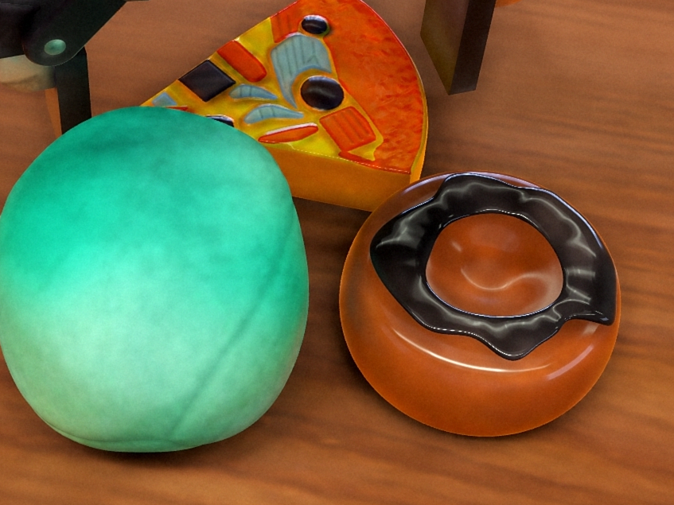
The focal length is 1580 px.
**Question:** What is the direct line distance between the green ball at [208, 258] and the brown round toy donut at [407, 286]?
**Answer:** 53 millimeters

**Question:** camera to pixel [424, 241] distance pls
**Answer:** 333 millimeters

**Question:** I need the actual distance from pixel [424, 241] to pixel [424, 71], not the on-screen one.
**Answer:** 78 millimeters

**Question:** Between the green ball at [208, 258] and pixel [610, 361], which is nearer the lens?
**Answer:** The green ball at [208, 258]

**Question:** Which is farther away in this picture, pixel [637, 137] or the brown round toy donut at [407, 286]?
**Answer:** Pixel [637, 137]

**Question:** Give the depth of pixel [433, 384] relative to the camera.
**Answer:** 320 millimeters

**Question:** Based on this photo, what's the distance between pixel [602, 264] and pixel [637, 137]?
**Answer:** 68 millimeters

